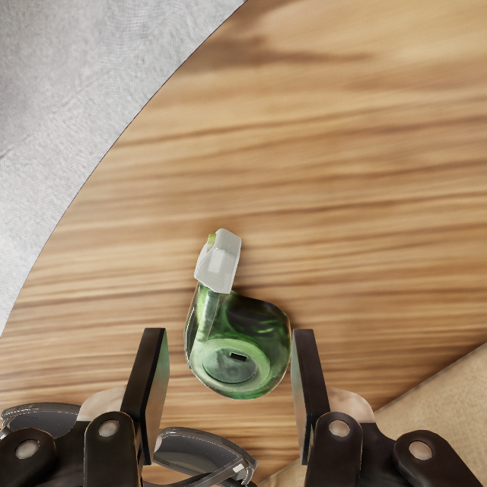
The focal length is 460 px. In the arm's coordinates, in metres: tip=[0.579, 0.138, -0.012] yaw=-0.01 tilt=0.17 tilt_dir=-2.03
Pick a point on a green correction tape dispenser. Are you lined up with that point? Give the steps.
Green correction tape dispenser: pixel (224, 326)
Where the gripper would land: (233, 317)
Error right in the image ≈ -0.004 m
Error up in the image ≈ -0.006 m
Image right, in the arm's axes = (cos(yaw), sin(yaw)) = (cos(-0.01), sin(-0.01)) = (1.000, -0.010)
Image up, in the arm's axes = (-sin(yaw), cos(yaw)) = (0.010, 1.000)
Move = error right × image right + error up × image up = -0.004 × (1.000, -0.010) + (-0.006) × (0.010, 1.000) = (-0.004, -0.006) m
Goal = tip + move = (0.579, 0.138) + (-0.004, -0.006) = (0.575, 0.132) m
Length of the move = √((-0.004)² + (-0.006)²) = 0.007 m
Lined up (within 0.02 m)? 0.007 < 0.02, so yes
